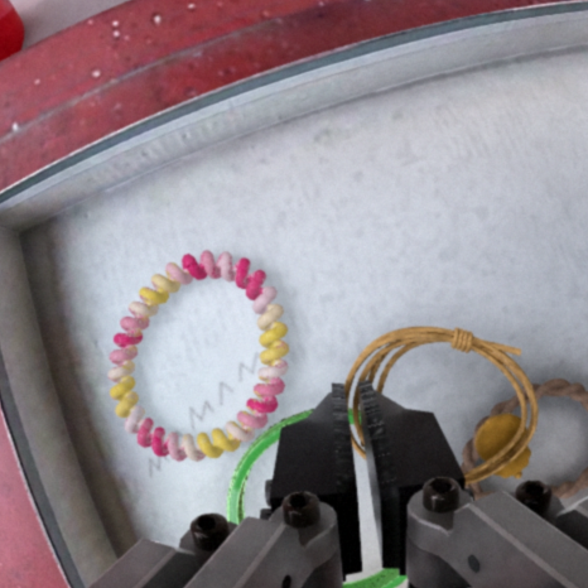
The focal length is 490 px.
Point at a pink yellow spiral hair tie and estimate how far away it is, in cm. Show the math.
Position in the image: (125, 356)
Endpoints: (198, 265), (198, 461)
Apparent size = 461 − 265 = 196 px
True size ≈ 7.0 cm
Depth = focal length × true size / apparent size = 490 × 7.0 / 196 = 17.5 cm
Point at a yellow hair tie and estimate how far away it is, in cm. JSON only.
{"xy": [510, 441], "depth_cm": 13.1}
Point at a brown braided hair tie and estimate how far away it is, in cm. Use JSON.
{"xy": [555, 385], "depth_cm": 16.3}
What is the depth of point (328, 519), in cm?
6.5
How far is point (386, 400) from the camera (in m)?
0.113
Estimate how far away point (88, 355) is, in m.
0.178
